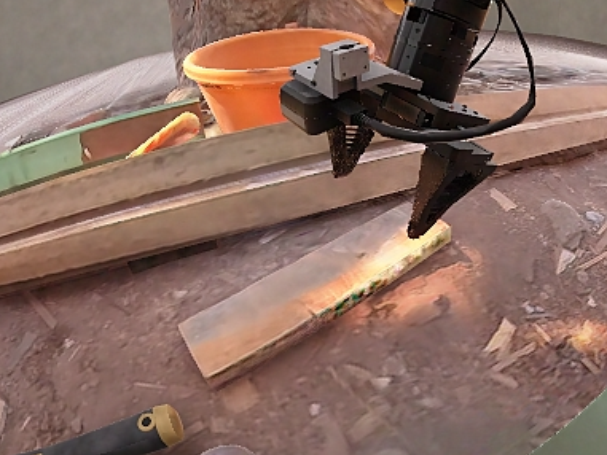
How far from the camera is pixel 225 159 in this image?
366mm

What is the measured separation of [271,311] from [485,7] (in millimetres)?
271

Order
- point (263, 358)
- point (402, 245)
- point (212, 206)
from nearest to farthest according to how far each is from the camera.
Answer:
1. point (263, 358)
2. point (402, 245)
3. point (212, 206)

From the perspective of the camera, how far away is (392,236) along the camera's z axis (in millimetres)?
344

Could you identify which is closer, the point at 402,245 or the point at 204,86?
the point at 402,245

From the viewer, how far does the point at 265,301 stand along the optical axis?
305mm

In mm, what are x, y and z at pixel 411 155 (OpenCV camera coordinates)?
(120, -81, 399)

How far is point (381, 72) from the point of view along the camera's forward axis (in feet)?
0.66

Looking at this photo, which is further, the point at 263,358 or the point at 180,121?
the point at 180,121

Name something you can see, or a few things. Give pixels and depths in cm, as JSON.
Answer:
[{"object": "small wooden plank", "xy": [336, 269], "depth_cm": 32.2}]

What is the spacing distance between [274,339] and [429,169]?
0.548 feet

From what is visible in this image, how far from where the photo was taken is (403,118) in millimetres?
223

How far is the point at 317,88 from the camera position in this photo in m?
0.20

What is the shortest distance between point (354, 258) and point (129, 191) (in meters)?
0.23

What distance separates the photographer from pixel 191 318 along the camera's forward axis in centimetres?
29.9

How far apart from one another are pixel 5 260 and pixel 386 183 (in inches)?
16.85

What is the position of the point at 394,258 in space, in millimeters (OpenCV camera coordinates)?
(80, 28, 322)

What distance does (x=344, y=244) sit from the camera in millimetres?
345
